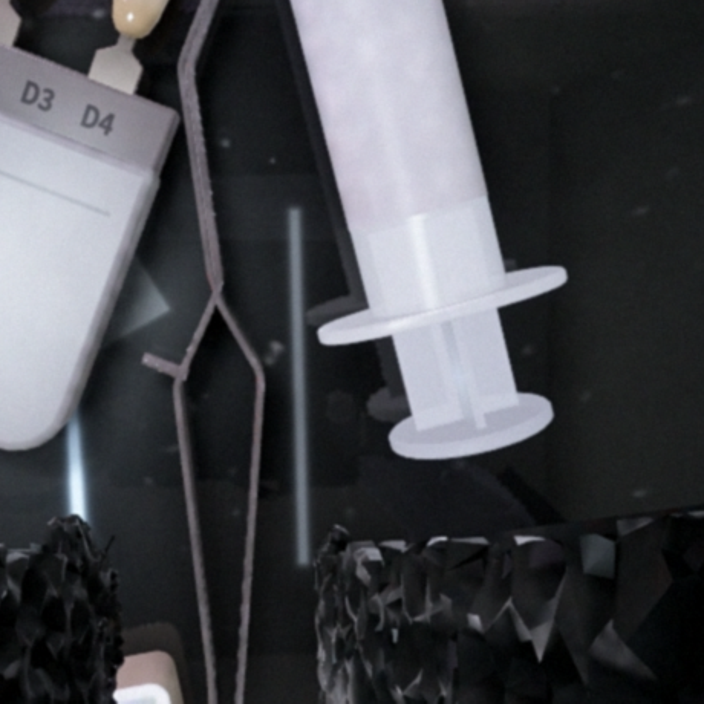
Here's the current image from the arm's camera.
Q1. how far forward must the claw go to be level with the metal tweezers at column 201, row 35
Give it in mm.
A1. 34 millimeters

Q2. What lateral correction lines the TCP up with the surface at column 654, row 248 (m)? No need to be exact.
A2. right 0.06 meters

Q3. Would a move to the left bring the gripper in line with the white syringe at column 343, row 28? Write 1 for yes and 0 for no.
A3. 0

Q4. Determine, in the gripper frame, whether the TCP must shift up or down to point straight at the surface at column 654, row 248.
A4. up

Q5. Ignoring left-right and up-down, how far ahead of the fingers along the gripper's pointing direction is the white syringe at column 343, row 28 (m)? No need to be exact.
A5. 0.02 meters

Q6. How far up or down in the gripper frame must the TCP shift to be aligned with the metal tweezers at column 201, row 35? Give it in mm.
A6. up 65 millimeters

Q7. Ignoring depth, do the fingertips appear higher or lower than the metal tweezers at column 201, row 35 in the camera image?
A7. lower

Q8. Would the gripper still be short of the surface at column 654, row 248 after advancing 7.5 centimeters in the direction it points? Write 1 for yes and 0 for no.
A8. 0

